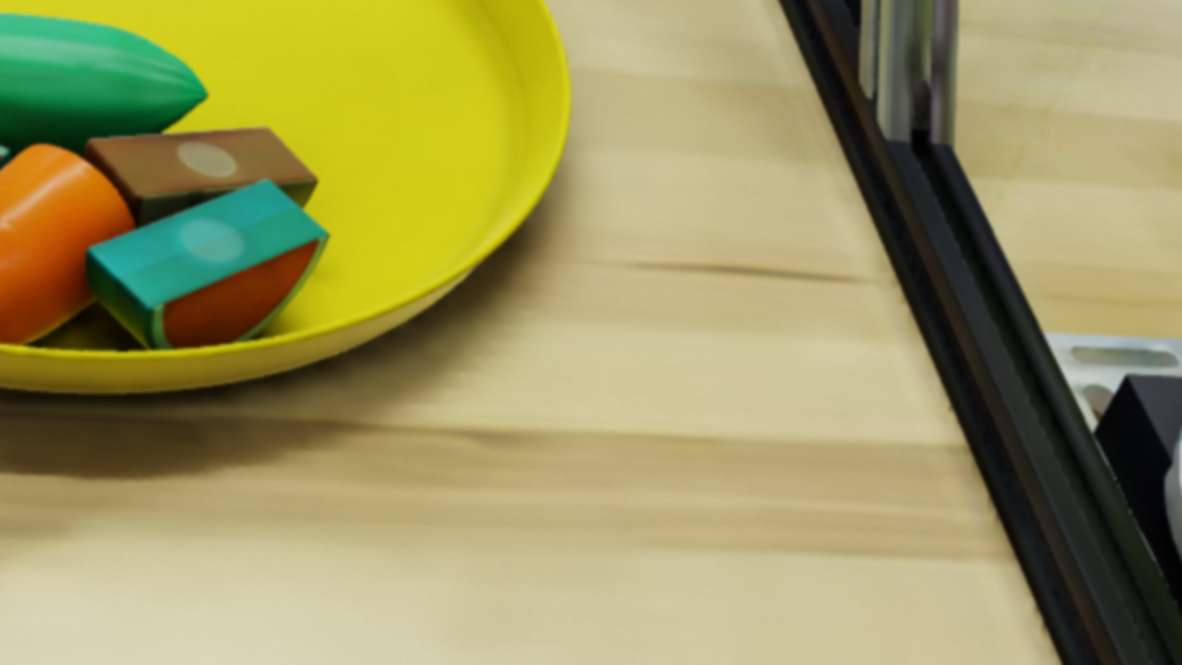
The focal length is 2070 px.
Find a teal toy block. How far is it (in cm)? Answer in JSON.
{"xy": [242, 282], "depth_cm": 43.8}
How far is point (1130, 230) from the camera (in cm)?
57.1
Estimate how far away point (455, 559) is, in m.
0.43
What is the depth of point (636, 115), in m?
0.56
